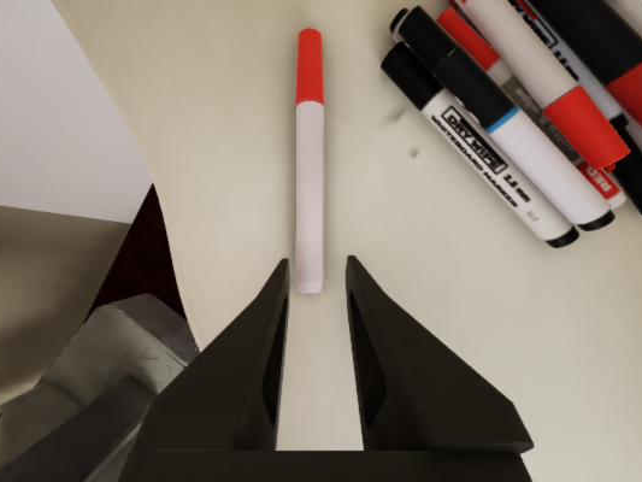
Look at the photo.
> Need depth of the red capped marker near 305,241 from the camera. In mm, please. Tell me briefly.
Roughly 137 mm.
> Checking: how far is pixel 469,4 from the black capped white marker near 512,180? In mm, please. Tell me briefly.
I get 94 mm.
> Tell me the distance from the viewpoint to the black capped white marker near 512,180. In mm, please. Tell me briefly.
143 mm from the camera.
> How far is pixel 165,34 from where the picture was taken? In mm, please. Tell me briefly.
151 mm, roughly.
> How far would I have to move to get from pixel 29,352 to the red capped marker near 305,241 in a straight line? In mm, please. Tell me briefly.
1181 mm or so.
> Depth reading at pixel 559,366? In mm, please. Tell me briefly.
Pixel 559,366 sits about 157 mm away.
